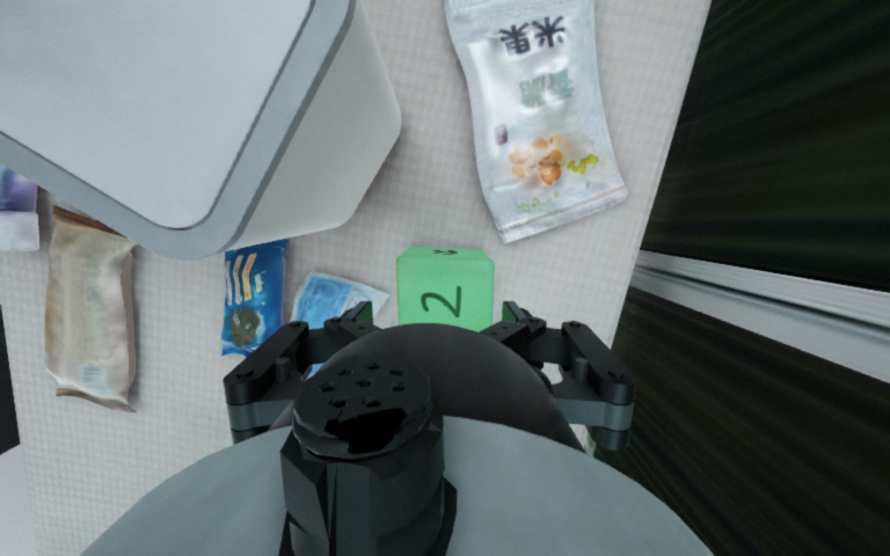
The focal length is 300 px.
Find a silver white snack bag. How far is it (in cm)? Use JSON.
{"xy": [533, 61], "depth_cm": 23.5}
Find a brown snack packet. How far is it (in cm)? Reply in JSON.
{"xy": [86, 300], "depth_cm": 27.1}
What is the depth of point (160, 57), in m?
0.110
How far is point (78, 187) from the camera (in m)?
0.119
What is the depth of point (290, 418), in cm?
5.0
